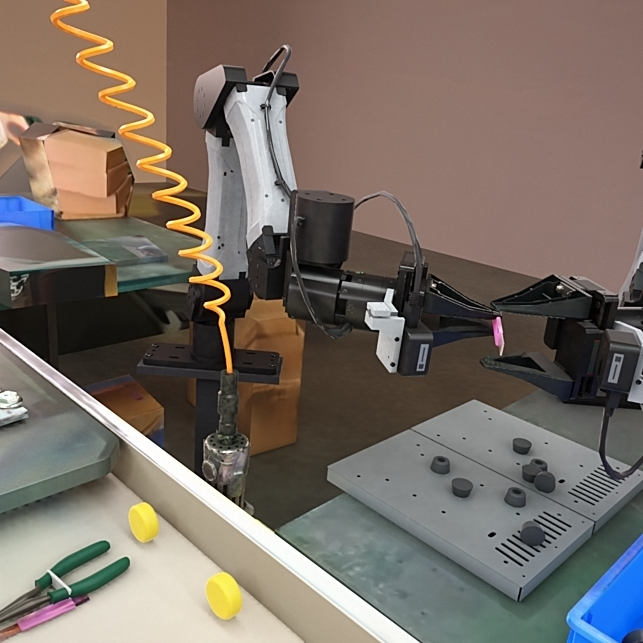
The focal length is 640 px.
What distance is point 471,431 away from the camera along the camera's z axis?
815mm

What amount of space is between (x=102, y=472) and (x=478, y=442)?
1.453 feet

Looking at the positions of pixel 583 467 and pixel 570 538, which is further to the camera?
pixel 583 467

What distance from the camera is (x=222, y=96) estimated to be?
73.5cm

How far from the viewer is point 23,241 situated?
1.392 meters

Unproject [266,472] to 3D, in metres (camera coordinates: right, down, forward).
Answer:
(-0.177, 0.490, 2.085)

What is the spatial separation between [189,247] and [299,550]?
1.241 m

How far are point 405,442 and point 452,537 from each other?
17.8 cm

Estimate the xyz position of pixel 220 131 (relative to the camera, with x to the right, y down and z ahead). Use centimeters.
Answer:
(-12.4, -23.3, 78.9)

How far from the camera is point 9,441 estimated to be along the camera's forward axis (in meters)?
0.734

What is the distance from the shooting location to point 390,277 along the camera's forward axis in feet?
2.068

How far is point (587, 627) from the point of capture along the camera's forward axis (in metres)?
0.421

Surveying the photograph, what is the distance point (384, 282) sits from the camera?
62.1 centimetres

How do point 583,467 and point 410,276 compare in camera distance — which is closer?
point 410,276

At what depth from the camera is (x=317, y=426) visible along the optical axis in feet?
7.913

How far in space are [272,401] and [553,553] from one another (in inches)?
63.54

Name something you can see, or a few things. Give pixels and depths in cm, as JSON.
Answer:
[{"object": "green handled pliers", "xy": [86, 586], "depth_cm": 60.3}, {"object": "grey slotted cylinder", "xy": [228, 460], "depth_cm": 69.5}]

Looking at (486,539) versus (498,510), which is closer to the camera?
(486,539)
